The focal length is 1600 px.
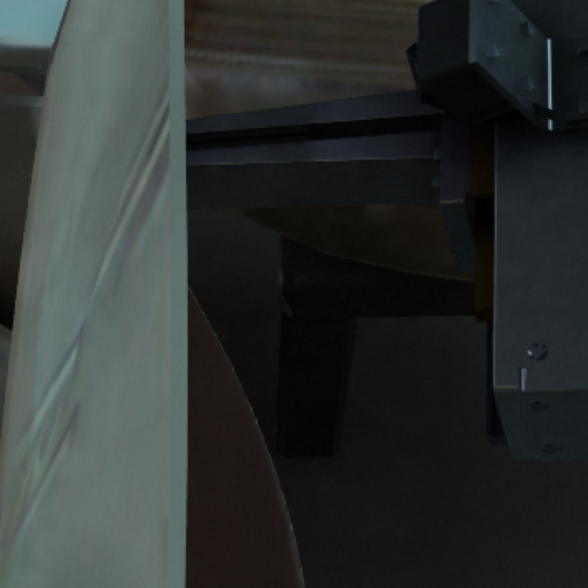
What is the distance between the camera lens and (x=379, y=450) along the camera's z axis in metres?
1.25

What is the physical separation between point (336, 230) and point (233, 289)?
42.2 centimetres

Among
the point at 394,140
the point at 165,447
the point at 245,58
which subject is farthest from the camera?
the point at 245,58

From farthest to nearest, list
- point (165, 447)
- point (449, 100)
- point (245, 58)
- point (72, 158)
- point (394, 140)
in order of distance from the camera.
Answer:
point (245, 58) > point (72, 158) > point (394, 140) > point (449, 100) > point (165, 447)

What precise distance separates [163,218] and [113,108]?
70mm

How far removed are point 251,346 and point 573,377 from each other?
0.93 m

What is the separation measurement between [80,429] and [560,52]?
15.5cm

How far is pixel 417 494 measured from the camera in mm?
1234

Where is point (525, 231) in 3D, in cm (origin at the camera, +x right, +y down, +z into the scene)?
(5.6, -1.5, 38.5)

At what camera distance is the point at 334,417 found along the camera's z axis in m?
1.17

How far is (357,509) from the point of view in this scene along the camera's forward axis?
1.23 meters

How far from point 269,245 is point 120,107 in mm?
906

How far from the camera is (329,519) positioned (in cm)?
122.3

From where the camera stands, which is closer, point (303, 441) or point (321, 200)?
point (321, 200)

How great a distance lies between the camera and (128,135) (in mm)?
412

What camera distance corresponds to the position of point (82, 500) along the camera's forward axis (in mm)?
395

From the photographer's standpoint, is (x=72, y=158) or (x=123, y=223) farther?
(x=72, y=158)

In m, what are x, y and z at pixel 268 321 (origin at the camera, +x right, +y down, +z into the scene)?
(-0.021, 0.022, 1.298)

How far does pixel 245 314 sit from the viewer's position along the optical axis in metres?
1.30

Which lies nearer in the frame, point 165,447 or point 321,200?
point 165,447

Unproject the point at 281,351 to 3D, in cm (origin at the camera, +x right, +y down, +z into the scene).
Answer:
(-0.8, 3.9, 107.7)

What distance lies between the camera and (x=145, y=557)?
0.34m

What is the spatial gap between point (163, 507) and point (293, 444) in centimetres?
87.9
